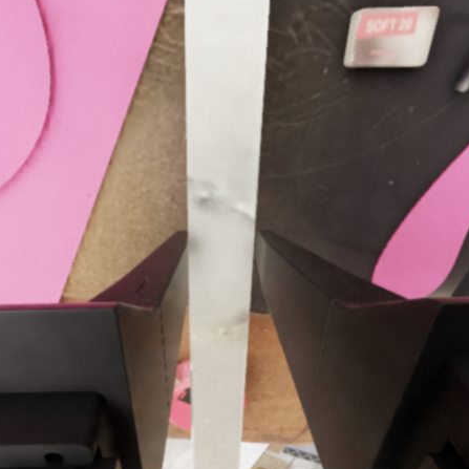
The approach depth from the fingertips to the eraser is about 0.044 m.
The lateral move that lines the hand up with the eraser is 0.065 m right.
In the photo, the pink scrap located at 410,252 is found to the right of the gripper.
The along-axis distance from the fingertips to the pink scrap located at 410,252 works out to 0.050 m.
